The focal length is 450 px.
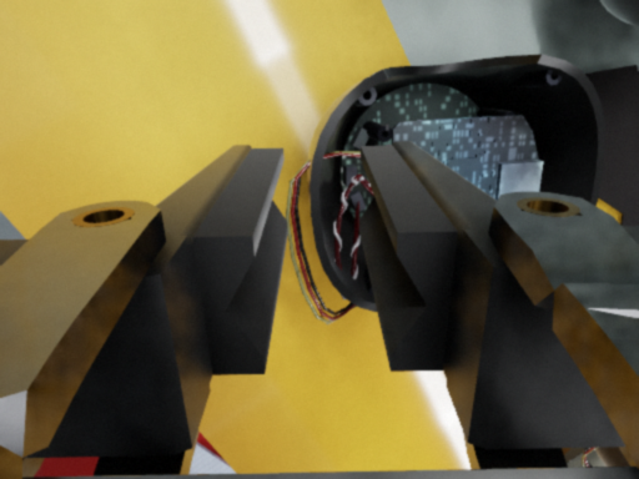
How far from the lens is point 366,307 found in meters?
0.127

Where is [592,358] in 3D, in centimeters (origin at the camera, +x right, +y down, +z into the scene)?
(1.7, 0.7, 2.8)

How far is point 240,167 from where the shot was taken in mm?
88

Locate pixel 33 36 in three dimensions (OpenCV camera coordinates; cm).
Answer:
(-8.0, -5.7, 12.5)

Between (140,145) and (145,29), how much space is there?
3.4 cm

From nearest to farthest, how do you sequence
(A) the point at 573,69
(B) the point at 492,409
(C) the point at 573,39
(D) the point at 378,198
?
(B) the point at 492,409 → (D) the point at 378,198 → (A) the point at 573,69 → (C) the point at 573,39

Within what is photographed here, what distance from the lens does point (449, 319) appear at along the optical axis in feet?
0.197

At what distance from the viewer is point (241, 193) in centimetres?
7.2

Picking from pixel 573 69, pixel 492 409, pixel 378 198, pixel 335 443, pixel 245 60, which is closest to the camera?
pixel 492 409

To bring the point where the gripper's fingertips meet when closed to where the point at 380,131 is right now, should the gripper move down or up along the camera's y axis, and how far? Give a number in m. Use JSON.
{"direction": "up", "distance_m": 0.021}

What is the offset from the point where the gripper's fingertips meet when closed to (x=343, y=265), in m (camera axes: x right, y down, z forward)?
(0.007, 0.019, 0.032)

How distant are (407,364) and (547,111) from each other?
4.44 inches

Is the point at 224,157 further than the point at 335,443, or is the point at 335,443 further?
the point at 335,443

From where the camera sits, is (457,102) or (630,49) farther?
(630,49)

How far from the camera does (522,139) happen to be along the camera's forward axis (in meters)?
0.140

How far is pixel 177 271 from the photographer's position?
0.050 metres

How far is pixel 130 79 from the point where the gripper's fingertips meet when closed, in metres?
0.075

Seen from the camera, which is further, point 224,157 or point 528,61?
point 528,61

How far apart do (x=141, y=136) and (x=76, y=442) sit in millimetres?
109

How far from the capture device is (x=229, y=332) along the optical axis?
0.201 feet

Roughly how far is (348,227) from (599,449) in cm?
16.7

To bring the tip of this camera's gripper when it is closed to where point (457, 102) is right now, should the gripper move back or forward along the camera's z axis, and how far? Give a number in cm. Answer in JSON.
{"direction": "forward", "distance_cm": 4.2}

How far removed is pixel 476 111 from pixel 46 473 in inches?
24.34

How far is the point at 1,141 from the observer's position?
131 millimetres

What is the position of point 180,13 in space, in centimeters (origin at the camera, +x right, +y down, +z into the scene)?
(-4.2, -6.8, 13.4)

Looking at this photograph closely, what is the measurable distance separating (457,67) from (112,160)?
109mm

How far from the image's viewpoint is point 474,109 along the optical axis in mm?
151
